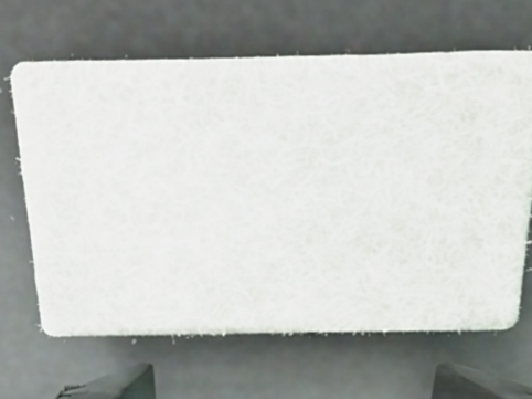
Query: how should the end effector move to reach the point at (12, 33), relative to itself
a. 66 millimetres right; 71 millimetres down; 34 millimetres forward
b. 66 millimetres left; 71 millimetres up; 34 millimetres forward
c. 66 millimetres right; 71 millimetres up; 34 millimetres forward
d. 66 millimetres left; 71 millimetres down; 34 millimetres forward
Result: b.
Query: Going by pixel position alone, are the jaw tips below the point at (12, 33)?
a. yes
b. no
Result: a.
